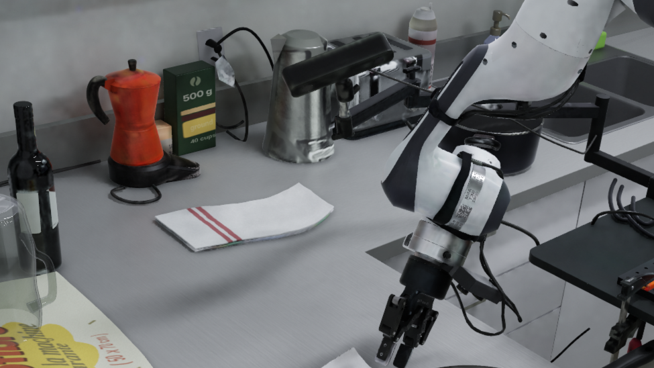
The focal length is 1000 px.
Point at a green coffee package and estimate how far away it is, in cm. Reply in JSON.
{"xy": [197, 124], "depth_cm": 222.4}
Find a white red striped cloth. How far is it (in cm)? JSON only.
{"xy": [277, 211], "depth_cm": 201.4}
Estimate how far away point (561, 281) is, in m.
2.597
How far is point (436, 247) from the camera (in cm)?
148.9
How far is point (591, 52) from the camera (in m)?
1.289
